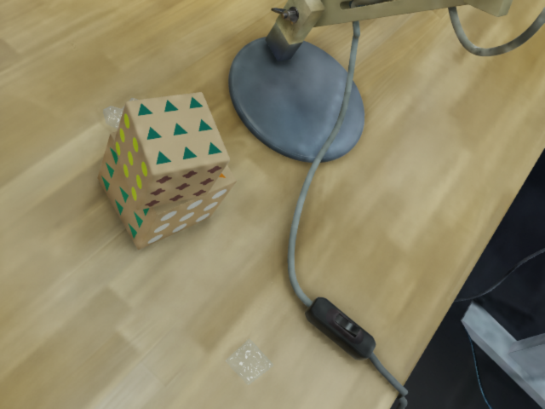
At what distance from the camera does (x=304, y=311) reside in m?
0.48

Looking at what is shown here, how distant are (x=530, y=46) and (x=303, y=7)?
43.3 cm

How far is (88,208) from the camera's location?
1.467 feet

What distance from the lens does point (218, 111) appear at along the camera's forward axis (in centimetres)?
53.6

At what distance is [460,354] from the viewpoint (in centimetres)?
144.3

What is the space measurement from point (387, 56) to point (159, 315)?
40.9 cm

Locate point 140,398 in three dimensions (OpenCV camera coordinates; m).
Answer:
(-0.093, 0.137, 0.403)

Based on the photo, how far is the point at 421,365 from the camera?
54.48 inches

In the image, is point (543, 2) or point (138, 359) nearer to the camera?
point (138, 359)

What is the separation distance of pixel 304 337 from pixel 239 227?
0.354 ft

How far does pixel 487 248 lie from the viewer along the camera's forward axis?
64.50 inches

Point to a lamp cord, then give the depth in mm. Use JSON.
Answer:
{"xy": [301, 198], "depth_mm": 507}

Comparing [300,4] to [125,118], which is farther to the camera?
[300,4]

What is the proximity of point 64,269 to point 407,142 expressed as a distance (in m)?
0.38

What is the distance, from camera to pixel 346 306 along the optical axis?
0.50 metres

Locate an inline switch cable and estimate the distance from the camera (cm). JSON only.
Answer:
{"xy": [381, 369], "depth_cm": 48.1}

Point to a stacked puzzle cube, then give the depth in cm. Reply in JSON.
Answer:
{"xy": [169, 136], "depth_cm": 35.8}

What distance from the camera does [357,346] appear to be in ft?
1.54

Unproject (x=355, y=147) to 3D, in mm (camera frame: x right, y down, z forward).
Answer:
(85, -58, 585)

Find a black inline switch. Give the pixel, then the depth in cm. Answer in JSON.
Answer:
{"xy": [349, 342], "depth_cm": 46.8}
